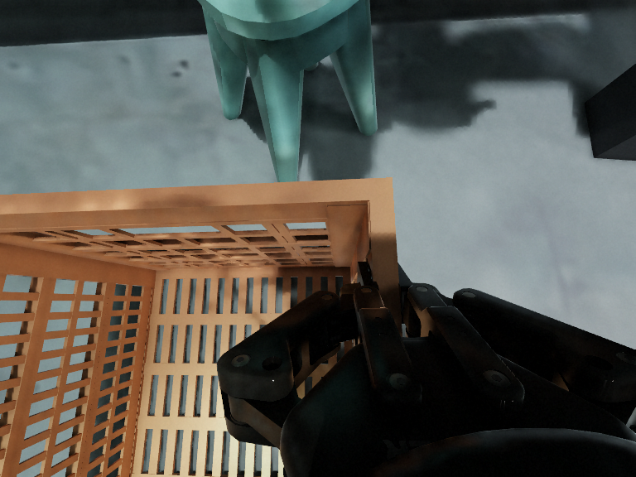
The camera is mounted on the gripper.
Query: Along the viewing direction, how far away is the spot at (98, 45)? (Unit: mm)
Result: Estimated at 558 mm.
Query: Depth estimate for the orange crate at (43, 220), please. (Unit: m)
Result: 0.181 m, roughly.
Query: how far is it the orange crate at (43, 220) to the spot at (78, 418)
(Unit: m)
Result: They're about 0.257 m apart.
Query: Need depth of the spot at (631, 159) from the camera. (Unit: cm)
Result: The camera is 47.1 cm from the spot at (631, 159).
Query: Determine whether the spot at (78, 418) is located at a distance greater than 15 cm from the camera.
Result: Yes.
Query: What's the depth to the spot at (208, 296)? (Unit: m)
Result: About 0.433 m from the camera.
